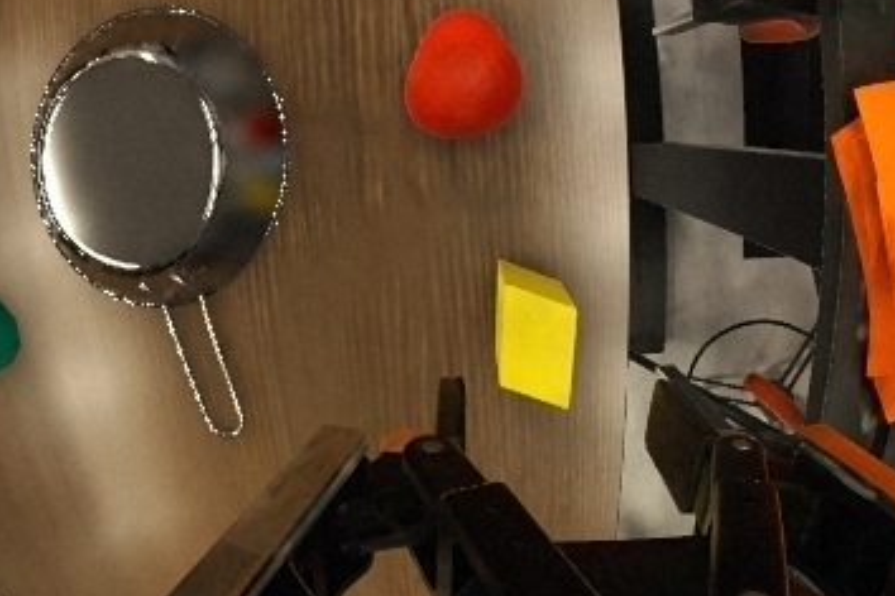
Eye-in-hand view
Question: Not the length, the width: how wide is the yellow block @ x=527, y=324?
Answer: 1.1 inches

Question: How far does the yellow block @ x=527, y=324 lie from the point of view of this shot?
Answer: 8.3 inches

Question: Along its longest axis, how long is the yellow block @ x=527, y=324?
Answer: 1.8 inches

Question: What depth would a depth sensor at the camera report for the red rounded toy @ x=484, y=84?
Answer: 7.3 inches

